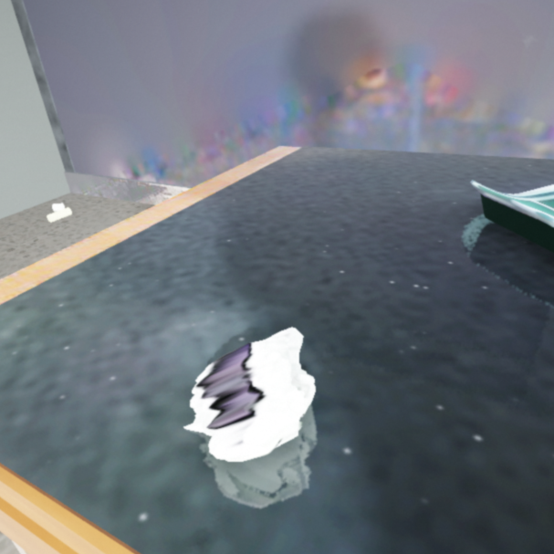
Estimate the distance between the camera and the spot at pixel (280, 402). Approximately 20.6 centimeters
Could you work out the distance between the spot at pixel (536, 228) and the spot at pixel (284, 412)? Approximately 30.7 centimeters
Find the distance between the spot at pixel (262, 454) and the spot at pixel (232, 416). Approximately 2.2 centimeters
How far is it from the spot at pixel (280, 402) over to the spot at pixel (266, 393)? Approximately 0.8 centimeters
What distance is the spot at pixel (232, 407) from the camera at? Approximately 21.0 centimeters
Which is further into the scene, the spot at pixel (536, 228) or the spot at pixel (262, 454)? The spot at pixel (536, 228)
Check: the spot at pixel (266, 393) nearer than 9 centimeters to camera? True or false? False
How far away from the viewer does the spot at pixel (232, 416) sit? Approximately 20.7 centimeters
